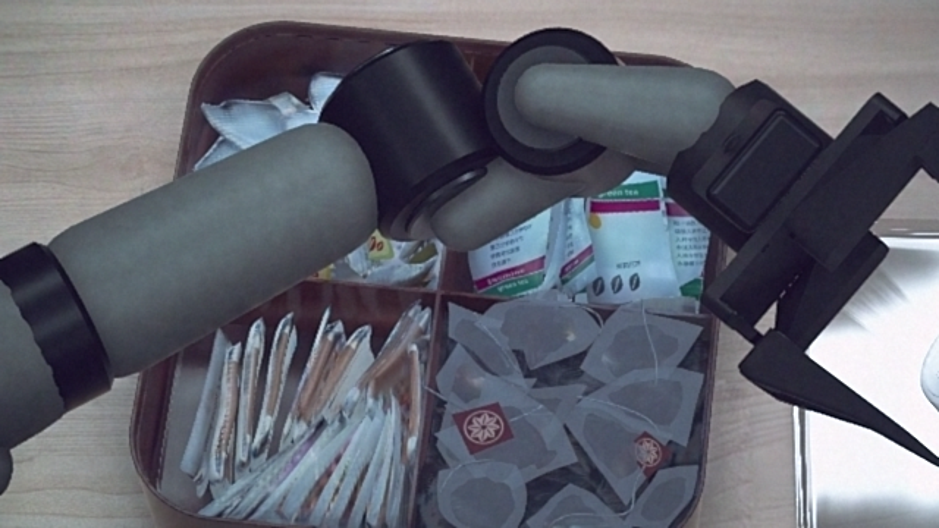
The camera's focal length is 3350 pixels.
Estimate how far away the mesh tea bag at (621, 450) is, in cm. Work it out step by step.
Actual size: about 4.6 cm
Opposite edges: (573, 409), (650, 475)
Size in the image = sqrt((650 - 573)^2 + (475 - 409)^2) = 101 px
Depth = focal length * actual size / size in the image = 3350 * 4.6 / 101 = 152.6 cm
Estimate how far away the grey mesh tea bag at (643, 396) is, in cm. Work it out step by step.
Actual size: about 2.9 cm
Opposite edges: (633, 426), (654, 368)
Size in the image = sqrt((654 - 633)^2 + (426 - 368)^2) = 62 px
Depth = focal length * actual size / size in the image = 3350 * 2.9 / 62 = 156.7 cm
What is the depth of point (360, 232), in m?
1.287
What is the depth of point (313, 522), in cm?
147.3
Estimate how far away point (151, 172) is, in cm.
161.7
